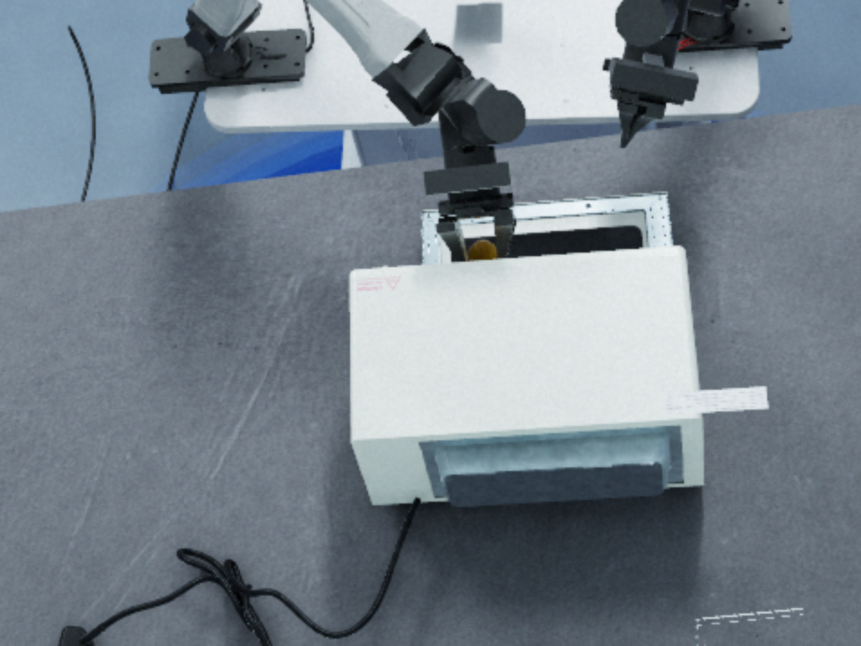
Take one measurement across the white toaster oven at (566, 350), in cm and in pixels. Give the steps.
Physical size ≈ 35.9 cm
Opposite edges: (350, 367), (694, 340)
Size in pixels = sqrt((694 - 350)^2 + (367 - 340)^2) = 345 px
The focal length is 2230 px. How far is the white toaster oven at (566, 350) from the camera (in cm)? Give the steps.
Distance from the camera = focal length * physical size / size in pixels = 2230 * 35.9 / 345 = 232.0 cm
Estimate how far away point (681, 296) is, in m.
2.324
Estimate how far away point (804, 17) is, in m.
3.620
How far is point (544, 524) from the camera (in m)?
2.429
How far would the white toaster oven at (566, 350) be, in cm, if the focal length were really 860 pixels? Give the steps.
Distance from the camera = focal length * physical size / size in pixels = 860 * 35.9 / 345 = 89.5 cm
